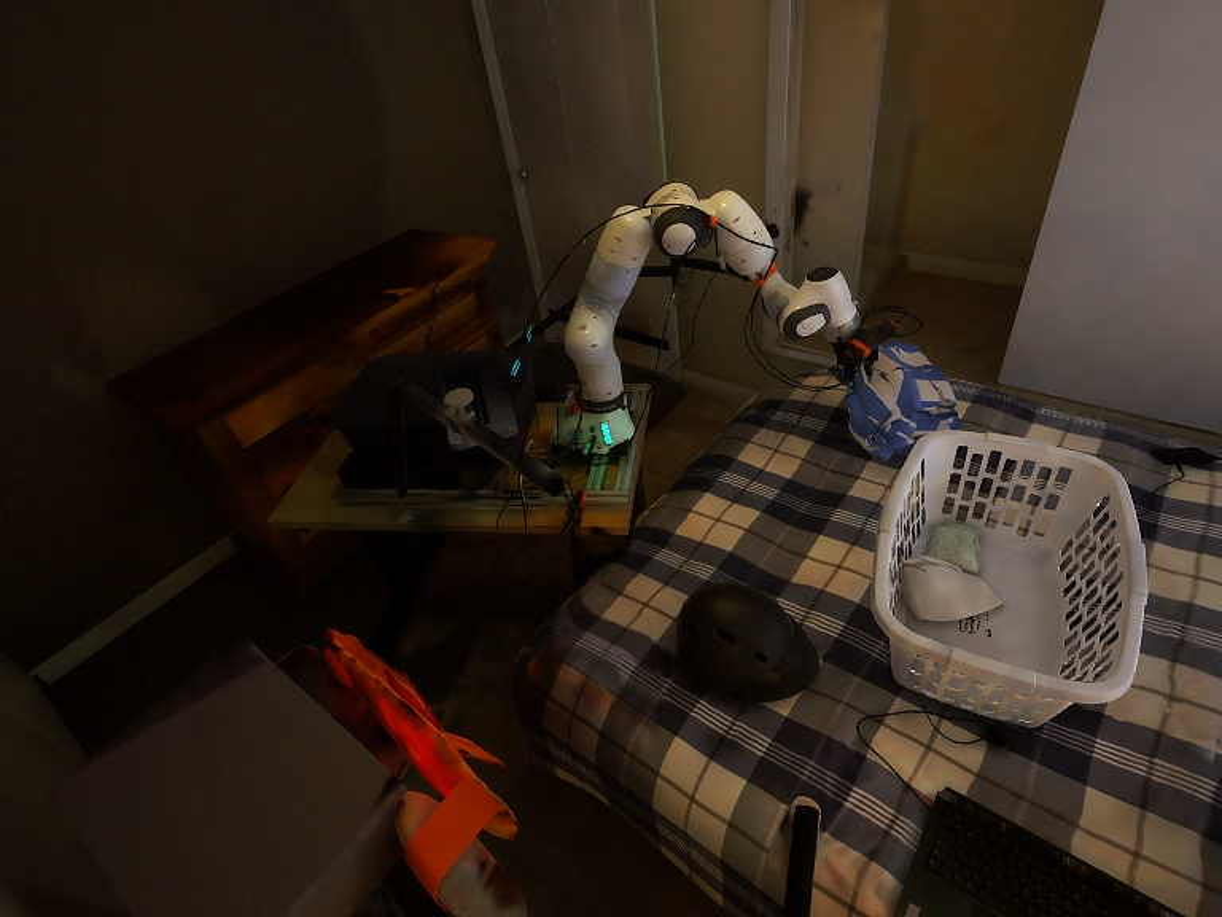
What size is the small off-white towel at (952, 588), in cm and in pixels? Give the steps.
Real span ≈ 18.3 cm
Edges: (900, 588), (989, 588)
Span in the image = 989 - 900 = 89 px
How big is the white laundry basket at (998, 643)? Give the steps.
Real span ≈ 57.8 cm
Edges: (986, 716), (1032, 439)
Span in the image = √((1032 - 986)² + (716 - 439)²) = 281 px
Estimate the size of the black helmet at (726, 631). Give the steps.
Real span ≈ 27.1 cm
Edges: (690, 595), (792, 697)
Span in the image = √((792 - 690)² + (697 - 595)²) = 144 px
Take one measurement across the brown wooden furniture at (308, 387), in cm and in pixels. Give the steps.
Real span ≈ 50.4 cm
Edges: (234, 432), (361, 356)
Span in the image = √((361 - 234)² + (432 - 356)²) = 148 px
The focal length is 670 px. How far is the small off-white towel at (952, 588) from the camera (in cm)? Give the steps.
Depth = focal length × real span / span in the image = 670 × 18.3 / 89 = 137.8 cm
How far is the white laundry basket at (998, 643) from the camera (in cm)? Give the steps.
Depth = focal length × real span / span in the image = 670 × 57.8 / 281 = 137.8 cm
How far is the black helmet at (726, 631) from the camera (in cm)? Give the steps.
Depth = focal length × real span / span in the image = 670 × 27.1 / 144 = 126.1 cm
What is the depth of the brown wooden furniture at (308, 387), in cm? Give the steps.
Depth = focal length × real span / span in the image = 670 × 50.4 / 148 = 228.2 cm
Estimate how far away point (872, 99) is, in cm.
231.9
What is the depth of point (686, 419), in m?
3.125
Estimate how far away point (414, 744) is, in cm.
114.9
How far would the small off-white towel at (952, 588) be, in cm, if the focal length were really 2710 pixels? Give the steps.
Depth = focal length × real span / span in the image = 2710 × 18.3 / 89 = 557.2 cm
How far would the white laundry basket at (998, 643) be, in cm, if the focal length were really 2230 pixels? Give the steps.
Depth = focal length × real span / span in the image = 2230 × 57.8 / 281 = 458.7 cm
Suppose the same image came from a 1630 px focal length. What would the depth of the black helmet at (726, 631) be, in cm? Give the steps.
Depth = focal length × real span / span in the image = 1630 × 27.1 / 144 = 306.8 cm
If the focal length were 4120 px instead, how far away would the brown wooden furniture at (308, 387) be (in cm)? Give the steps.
Depth = focal length × real span / span in the image = 4120 × 50.4 / 148 = 1403.0 cm
